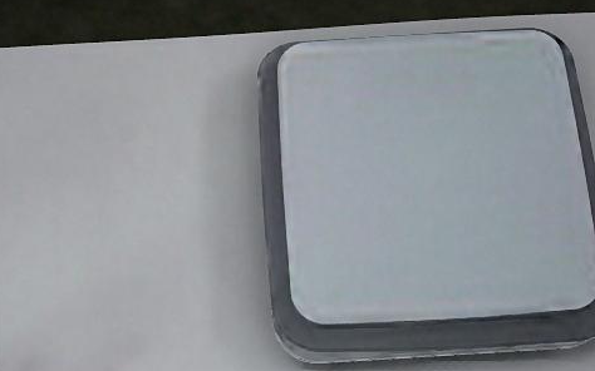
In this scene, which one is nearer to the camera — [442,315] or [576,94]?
[442,315]

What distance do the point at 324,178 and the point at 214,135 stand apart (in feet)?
0.189

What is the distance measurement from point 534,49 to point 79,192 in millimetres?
177

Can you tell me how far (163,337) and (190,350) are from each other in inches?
0.42

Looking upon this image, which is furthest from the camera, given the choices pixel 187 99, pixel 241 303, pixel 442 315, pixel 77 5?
pixel 77 5

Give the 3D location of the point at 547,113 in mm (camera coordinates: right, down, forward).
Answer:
(89, -26, 353)

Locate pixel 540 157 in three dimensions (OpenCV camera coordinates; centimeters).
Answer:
(8.5, -1.0, 34.6)

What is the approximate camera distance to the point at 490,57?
1.185ft

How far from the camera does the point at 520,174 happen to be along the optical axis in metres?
0.343

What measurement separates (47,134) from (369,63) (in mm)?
127

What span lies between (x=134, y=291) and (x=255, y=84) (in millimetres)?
96

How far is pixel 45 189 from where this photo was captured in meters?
0.366

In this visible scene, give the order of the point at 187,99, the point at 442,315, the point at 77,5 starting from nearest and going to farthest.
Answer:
1. the point at 442,315
2. the point at 187,99
3. the point at 77,5

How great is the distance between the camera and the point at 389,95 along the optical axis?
1.161ft

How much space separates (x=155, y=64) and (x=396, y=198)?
0.381 feet

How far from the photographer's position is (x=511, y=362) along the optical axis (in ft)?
1.134

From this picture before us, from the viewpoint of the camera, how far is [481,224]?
1.101ft

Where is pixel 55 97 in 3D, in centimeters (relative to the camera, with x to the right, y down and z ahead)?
(-9.5, -3.5, 38.1)

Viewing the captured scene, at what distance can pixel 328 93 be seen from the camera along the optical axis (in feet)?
1.160

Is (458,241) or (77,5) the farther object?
(77,5)

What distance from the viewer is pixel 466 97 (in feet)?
1.163

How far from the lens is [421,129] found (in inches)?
13.74

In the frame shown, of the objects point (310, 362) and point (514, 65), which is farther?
point (514, 65)
